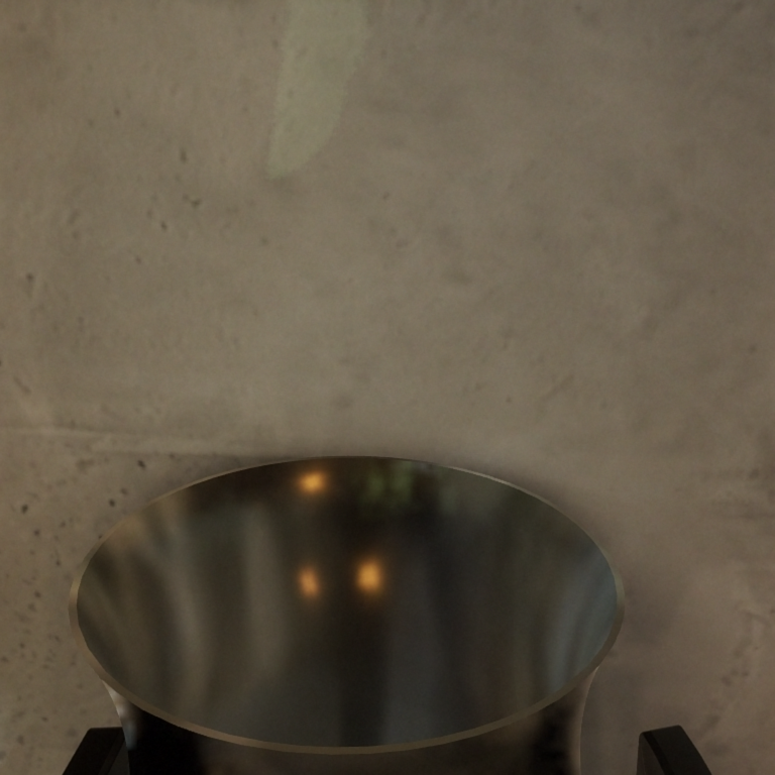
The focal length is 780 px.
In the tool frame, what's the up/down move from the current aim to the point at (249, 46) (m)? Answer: 0.121 meters up
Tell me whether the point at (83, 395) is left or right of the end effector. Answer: left
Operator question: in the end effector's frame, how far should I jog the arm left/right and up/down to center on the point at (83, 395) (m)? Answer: 0.059 meters left; 0.059 meters up
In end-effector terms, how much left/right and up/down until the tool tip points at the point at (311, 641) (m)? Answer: 0.015 meters left; 0.011 meters up
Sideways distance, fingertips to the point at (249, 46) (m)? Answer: 0.022 meters left
